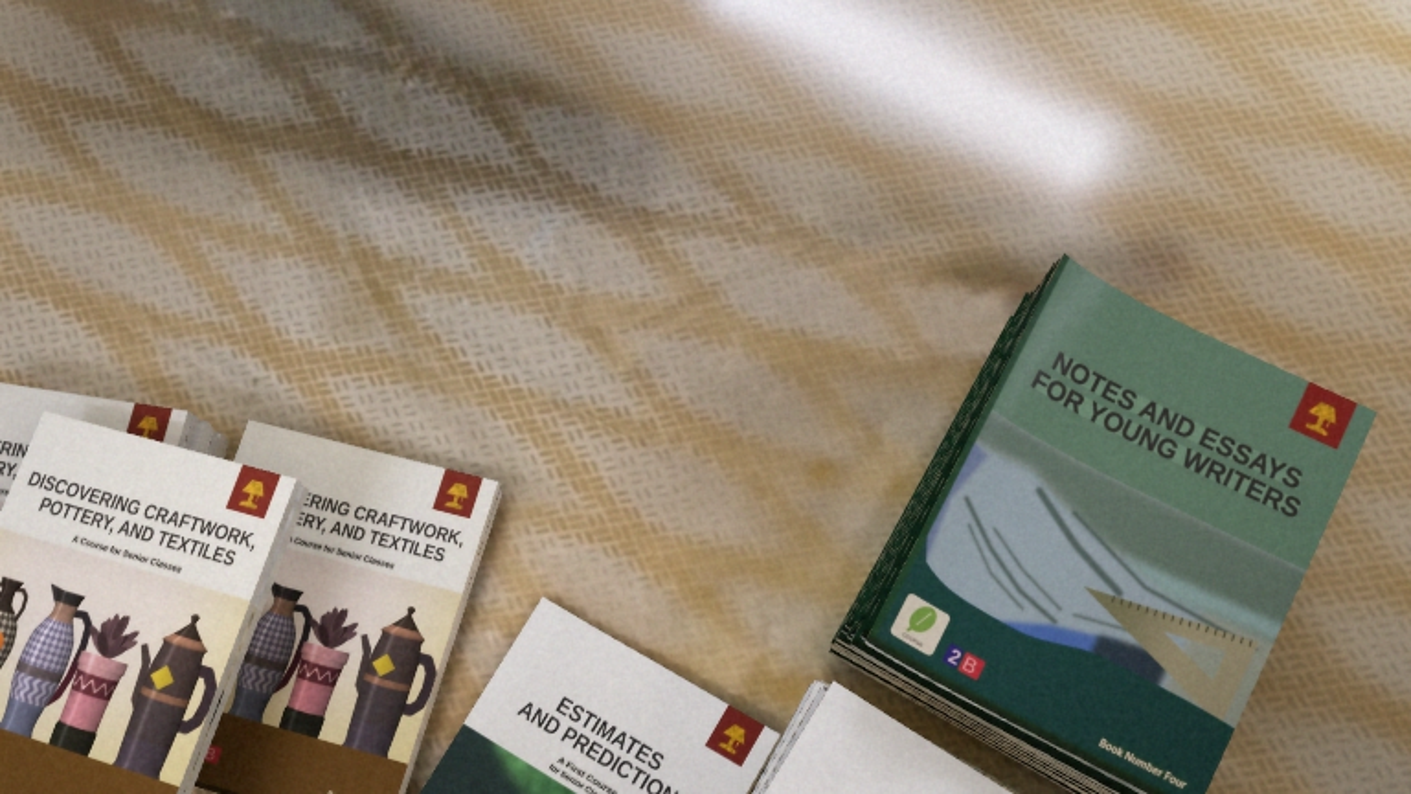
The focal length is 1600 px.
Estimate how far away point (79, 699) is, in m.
1.094
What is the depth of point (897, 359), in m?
1.251
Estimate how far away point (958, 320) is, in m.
1.255
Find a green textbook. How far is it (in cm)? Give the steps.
Pixel: (1130, 636)
Opposite edges: (1027, 733), (1224, 343)
Span in pixels = √((1224 − 1027)² + (733 − 343)²) = 437 px
Actual span ≈ 27.1 cm
Distance from the camera = focal length × actual span ÷ span in pixels = 1600 × 27.1 ÷ 437 = 99.2 cm
